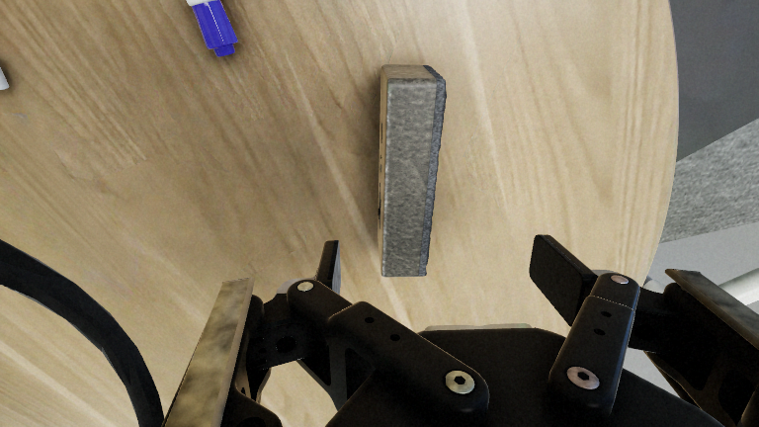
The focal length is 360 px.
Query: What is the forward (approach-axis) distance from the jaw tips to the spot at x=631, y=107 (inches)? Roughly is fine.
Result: 3in
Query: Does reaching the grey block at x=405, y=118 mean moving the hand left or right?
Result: left
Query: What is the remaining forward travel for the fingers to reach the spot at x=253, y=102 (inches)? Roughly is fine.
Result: 3in
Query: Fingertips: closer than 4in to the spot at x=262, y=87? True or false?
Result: false
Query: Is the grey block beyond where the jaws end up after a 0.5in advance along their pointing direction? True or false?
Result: true
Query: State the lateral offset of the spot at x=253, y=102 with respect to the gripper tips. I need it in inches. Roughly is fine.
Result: 4in to the left
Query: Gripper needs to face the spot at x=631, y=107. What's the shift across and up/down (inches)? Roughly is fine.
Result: 6in to the right and 2in up
